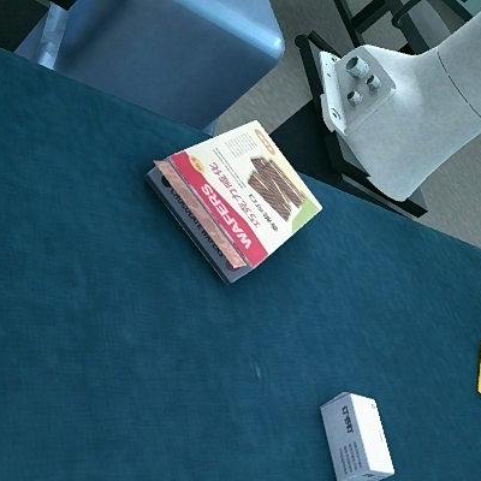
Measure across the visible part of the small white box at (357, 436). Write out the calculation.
Physical size ~ 4.2 cm
Edges: (328, 444), (383, 430)
Apparent size = sqrt((383 - 328)**2 + (444 - 430)**2) = 57 px
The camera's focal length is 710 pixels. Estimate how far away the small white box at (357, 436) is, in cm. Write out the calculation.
Depth = focal length * physical size / apparent size = 710 * 4.2 / 57 = 52.3 cm
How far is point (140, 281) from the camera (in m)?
0.463
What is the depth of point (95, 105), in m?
0.525
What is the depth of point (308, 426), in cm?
51.6
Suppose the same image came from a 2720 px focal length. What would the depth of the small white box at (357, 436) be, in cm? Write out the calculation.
Depth = focal length * physical size / apparent size = 2720 * 4.2 / 57 = 200.4 cm
